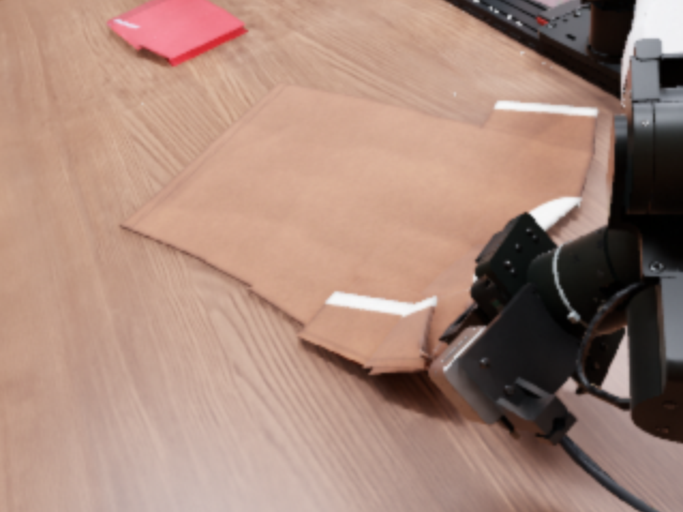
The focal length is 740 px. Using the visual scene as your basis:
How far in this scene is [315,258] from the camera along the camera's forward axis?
707 mm

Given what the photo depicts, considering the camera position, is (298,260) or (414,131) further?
(414,131)

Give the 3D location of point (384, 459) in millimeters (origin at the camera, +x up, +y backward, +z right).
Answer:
(-147, -545, 30)

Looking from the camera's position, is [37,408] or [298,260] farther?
[298,260]

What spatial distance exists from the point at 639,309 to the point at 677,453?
0.190 metres

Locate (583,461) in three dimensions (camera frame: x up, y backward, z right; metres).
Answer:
(-0.103, -0.388, 0.121)

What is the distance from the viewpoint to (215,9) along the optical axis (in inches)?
45.53

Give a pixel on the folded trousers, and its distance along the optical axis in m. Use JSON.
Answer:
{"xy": [191, 20], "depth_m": 1.143}

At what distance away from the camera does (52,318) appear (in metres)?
0.716

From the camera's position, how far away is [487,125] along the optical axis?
2.676 feet

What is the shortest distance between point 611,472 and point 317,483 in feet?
0.651

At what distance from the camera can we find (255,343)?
647 mm

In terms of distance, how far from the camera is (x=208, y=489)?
54.9 cm

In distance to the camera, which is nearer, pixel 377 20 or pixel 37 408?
pixel 37 408

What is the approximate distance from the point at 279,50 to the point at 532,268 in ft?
2.282

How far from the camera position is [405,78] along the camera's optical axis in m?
0.929

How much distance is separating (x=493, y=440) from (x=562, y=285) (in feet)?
0.519

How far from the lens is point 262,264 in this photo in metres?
0.713
